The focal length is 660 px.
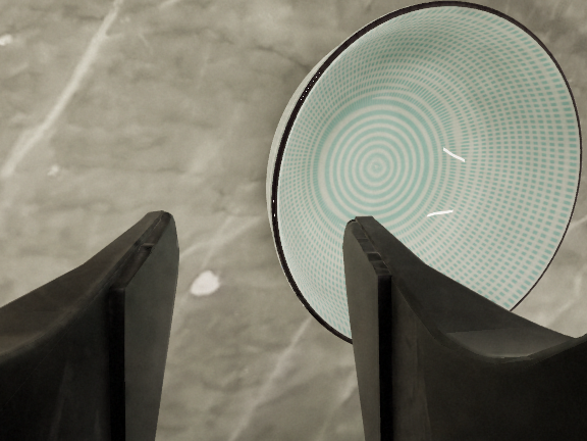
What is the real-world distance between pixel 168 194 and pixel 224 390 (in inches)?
3.34

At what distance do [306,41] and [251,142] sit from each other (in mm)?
42

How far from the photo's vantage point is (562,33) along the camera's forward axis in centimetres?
28.2

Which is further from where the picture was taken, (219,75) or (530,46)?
(219,75)

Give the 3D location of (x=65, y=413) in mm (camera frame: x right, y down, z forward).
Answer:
(-29, 25, 85)

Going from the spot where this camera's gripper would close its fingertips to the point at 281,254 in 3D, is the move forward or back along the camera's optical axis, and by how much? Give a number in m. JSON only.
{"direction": "forward", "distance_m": 0.053}

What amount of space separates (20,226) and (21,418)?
16.6 centimetres

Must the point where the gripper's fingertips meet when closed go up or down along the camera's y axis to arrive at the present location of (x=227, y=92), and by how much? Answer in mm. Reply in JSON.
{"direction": "up", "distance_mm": 43}

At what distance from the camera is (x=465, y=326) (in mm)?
82

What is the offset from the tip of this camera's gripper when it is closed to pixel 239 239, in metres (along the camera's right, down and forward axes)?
(-0.013, 0.010, 0.110)

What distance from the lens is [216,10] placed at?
9.01 inches

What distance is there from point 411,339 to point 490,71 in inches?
6.43

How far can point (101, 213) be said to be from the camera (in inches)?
9.12

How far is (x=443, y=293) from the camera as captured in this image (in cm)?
9.6

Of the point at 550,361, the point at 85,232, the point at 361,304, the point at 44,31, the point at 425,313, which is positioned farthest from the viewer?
the point at 85,232

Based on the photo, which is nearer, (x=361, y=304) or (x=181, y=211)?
(x=361, y=304)

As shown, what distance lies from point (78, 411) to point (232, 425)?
0.191 metres

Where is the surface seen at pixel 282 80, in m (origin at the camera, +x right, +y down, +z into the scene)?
(-0.004, -0.052, 0.243)

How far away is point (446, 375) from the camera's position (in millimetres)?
75

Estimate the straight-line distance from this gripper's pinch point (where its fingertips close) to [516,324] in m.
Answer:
0.072

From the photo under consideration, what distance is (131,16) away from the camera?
0.219m

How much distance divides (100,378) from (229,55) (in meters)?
0.158

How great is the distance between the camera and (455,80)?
238 millimetres

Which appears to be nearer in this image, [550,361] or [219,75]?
[550,361]

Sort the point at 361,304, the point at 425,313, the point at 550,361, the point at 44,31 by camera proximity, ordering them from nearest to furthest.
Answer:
the point at 550,361
the point at 425,313
the point at 361,304
the point at 44,31

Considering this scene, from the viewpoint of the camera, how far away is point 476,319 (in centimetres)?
8.5

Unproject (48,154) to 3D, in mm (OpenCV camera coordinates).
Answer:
(-82, -22, 221)
